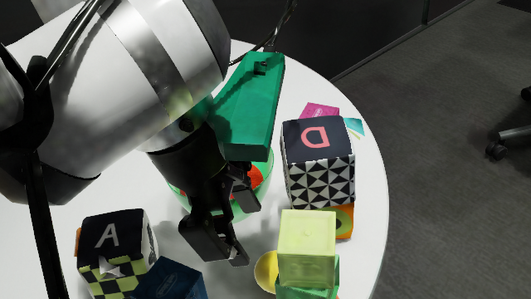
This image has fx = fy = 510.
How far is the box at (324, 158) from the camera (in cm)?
61.6
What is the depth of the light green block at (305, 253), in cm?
49.7
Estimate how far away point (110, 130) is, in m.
0.30
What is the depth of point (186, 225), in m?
0.47
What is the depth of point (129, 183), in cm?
79.3
